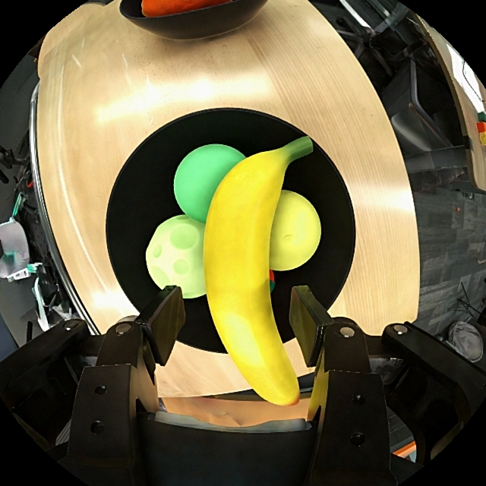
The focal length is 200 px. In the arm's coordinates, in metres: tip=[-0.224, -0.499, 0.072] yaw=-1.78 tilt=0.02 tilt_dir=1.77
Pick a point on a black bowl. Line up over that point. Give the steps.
Black bowl: pixel (206, 27)
Going straight down, the gripper lands at: (239, 275)
Gap right in the image ~ -0.031 m
Gap up in the image ~ 0.225 m
Image right, in the arm's axes = (cos(yaw), sin(yaw)) = (cos(-1.78), sin(-1.78)) = (-0.208, -0.978)
Image up, in the arm's axes = (-sin(yaw), cos(yaw)) = (0.978, -0.208)
Move = gap right * image right + gap up * image up = -0.031 * (-0.208, -0.978) + 0.225 * (0.978, -0.208) = (0.226, -0.016) m
Goal = tip + move = (-0.224, -0.499) + (0.226, -0.016) = (0.002, -0.515) m
Distance to move = sqrt(0.226**2 + (-0.016)**2) = 0.227 m
Lined up to begin with (within 0.02 m)? 0.227 >= 0.02, so no
